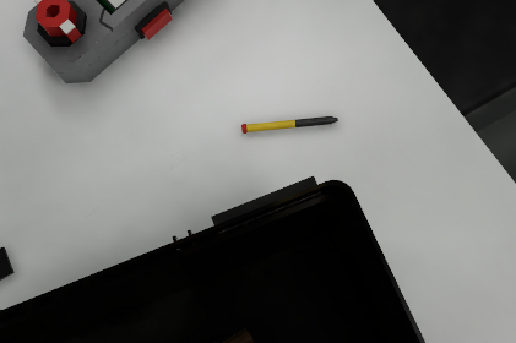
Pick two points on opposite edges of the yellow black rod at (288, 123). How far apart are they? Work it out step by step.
Real size ~ 8.2 cm
Edge pixels: (241, 128), (338, 119)
Size in pixels = sqrt((338 - 241)**2 + (128 - 119)**2) = 97 px
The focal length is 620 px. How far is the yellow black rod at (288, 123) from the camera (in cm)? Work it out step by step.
Distance = focal length * real size / size in pixels = 620 * 8.2 / 97 = 52.4 cm
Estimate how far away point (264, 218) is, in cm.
38.5
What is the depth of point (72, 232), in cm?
53.4
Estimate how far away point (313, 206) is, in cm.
38.7
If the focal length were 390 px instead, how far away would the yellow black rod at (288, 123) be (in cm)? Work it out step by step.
Distance = focal length * real size / size in pixels = 390 * 8.2 / 97 = 33.0 cm
